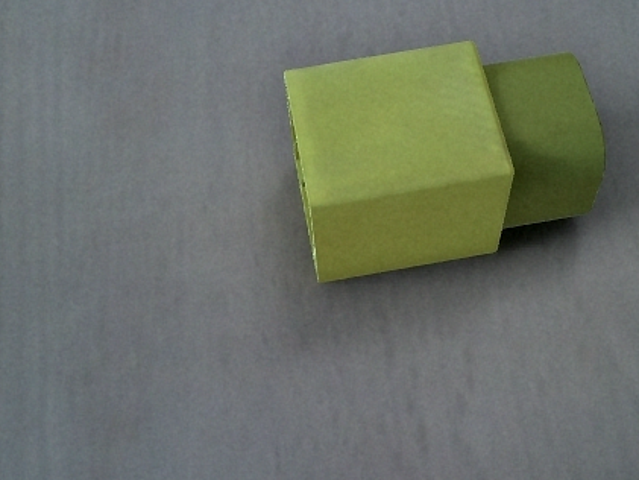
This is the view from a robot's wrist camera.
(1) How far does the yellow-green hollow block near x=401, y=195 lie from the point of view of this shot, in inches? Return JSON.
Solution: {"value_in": 7.2}
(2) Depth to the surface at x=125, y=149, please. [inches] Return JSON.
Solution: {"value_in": 8.9}
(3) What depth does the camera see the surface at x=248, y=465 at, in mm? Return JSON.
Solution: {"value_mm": 192}
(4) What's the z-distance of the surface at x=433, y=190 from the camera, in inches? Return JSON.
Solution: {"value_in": 7.2}
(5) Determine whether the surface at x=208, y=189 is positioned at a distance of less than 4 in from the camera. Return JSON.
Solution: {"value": false}
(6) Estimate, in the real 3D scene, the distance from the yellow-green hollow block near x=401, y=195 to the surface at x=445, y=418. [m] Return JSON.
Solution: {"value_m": 0.044}
